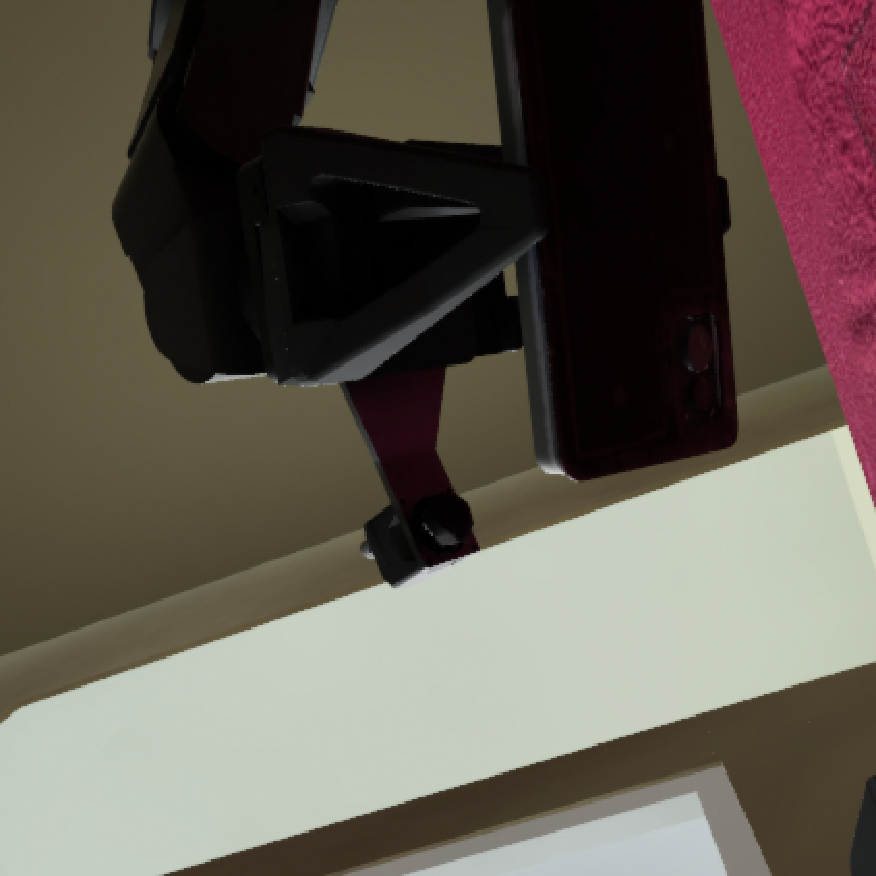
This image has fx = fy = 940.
Q: Would moving the gripper 3 inches in its pointing direction leave it still before point (576, 164)? Return a boolean.
A: True
Q: Looking at the gripper, is point (568, 7) off to its left or its right?
A: Right.
Q: Is point (576, 164) to your left, gripper-wise? Return a boolean.
A: False
Q: point (578, 406) less than 3.1 inches from the end effector fingertips
Return a boolean.
A: False
Q: Along the approach direction, how far must the gripper still advance to reach point (568, 7)?
A: 6.3 inches.
